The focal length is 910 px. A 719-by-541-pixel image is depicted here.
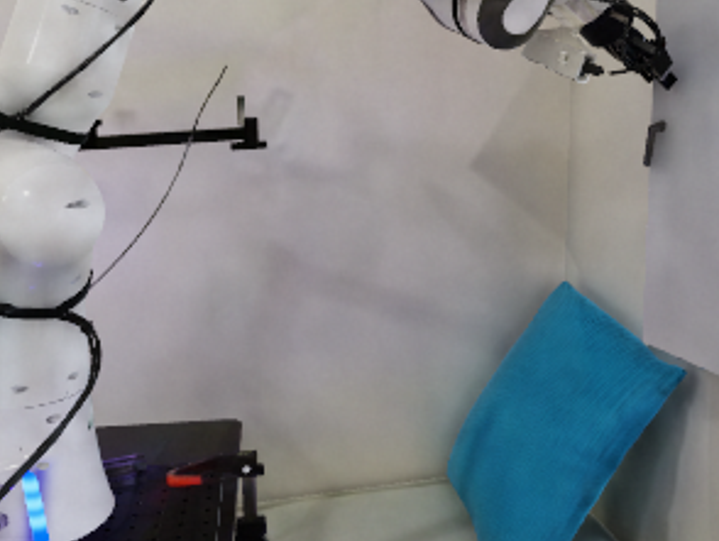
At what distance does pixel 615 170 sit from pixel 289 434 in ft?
2.699

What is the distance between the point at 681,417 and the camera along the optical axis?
152.0 centimetres

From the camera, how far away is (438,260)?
6.044 feet

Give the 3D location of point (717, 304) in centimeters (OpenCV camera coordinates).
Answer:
(48.2, 4.5, 121.1)

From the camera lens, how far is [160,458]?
1181 millimetres

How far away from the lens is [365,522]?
69.88 inches

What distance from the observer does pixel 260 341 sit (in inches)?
70.92

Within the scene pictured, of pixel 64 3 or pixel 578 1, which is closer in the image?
pixel 64 3

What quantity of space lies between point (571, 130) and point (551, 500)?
0.737 meters

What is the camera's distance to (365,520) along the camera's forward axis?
1784 mm

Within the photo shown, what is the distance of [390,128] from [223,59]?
13.52 inches

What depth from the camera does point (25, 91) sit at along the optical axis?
85.0cm

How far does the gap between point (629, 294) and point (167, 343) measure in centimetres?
86.9

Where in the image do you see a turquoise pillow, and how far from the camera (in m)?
[590, 414], 1.523 m

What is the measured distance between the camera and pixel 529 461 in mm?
1591

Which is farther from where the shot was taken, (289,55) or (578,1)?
(289,55)

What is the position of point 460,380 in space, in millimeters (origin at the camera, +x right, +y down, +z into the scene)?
(214, 225, 1919)
